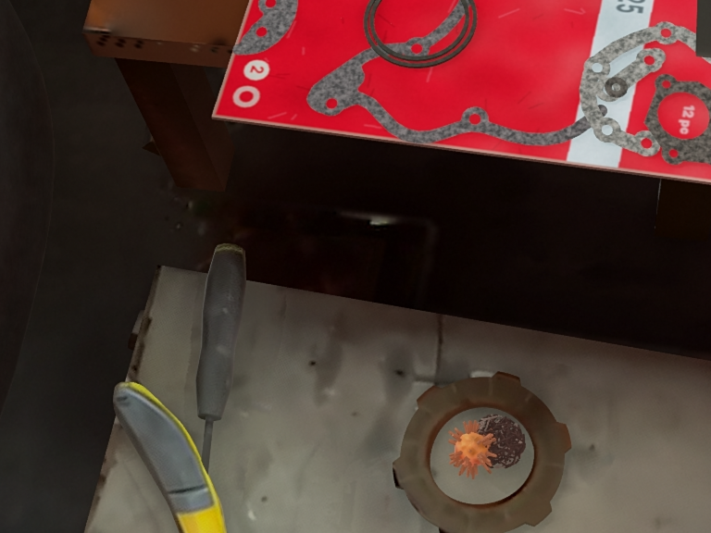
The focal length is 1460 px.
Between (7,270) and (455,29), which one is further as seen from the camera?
(7,270)

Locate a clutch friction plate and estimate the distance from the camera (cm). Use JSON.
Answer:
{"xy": [441, 407], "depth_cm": 83.3}

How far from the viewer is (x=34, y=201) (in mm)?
936

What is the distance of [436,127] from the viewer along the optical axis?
2.665 feet

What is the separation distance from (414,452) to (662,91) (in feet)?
0.802

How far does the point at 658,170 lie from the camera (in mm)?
783

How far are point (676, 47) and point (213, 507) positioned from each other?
1.195 feet

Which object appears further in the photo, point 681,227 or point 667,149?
point 681,227

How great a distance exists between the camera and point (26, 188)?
0.921 metres

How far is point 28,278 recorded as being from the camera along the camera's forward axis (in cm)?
93.4

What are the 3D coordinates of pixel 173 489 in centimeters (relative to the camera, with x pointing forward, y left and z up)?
(81.8, 10.2, -12.4)

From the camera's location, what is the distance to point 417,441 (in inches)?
32.53

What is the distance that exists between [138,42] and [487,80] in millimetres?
212

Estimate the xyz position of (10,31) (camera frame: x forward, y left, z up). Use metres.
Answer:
(0.930, 0.218, 0.149)

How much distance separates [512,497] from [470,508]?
2.4cm

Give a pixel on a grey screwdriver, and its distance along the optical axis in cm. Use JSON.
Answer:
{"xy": [223, 328], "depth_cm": 84.7}

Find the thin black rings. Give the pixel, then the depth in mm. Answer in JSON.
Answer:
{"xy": [467, 13], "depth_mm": 840}

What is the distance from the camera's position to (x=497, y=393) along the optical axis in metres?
0.833

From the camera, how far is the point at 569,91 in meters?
0.812
